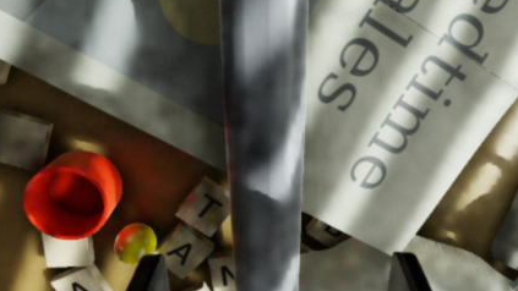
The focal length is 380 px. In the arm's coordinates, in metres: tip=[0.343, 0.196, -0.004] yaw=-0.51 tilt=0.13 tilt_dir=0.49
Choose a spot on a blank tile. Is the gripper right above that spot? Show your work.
Blank tile: pixel (30, 135)
Where the gripper would land: (275, 225)
Error right in the image ≈ -0.091 m
Error up in the image ≈ 0.032 m
Image right, in the arm's axes = (cos(yaw), sin(yaw)) = (cos(-0.51), sin(-0.51)) = (0.873, -0.488)
Image up, in the arm's axes = (-sin(yaw), cos(yaw)) = (0.488, 0.873)
Move = error right · image right + error up · image up = -0.091 · (0.873, -0.488) + 0.032 · (0.488, 0.873) = (-0.064, 0.072) m
New position = tip + move = (0.343, 0.196) + (-0.064, 0.072) = (0.279, 0.268) m
Distance to move = √((-0.064)² + 0.072²) = 0.096 m
Lined up (within 0.02 m)? 0.096 ≥ 0.02, so no
